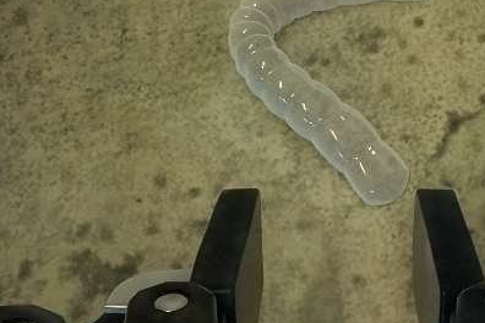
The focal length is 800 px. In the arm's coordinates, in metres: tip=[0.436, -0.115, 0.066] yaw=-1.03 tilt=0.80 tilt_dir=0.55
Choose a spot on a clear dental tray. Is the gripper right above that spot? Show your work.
Clear dental tray: pixel (252, 61)
Spot straight below the gripper: (341, 300)
Gap right in the image ≈ -0.023 m
Gap up in the image ≈ 0.061 m
Image right, in the arm's axes = (cos(yaw), sin(yaw)) = (cos(-1.03), sin(-1.03)) = (0.515, -0.857)
Image up, in the arm's axes = (-sin(yaw), cos(yaw)) = (0.857, 0.515)
Move = gap right × image right + gap up × image up = -0.023 × (0.515, -0.857) + 0.061 × (0.857, 0.515) = (0.040, 0.051) m
Goal = tip + move = (0.436, -0.115) + (0.040, 0.051) = (0.476, -0.064) m
Length of the move = √(0.040² + 0.051²) = 0.065 m
Lined up (within 0.02 m)? 0.065 ≥ 0.02, so no
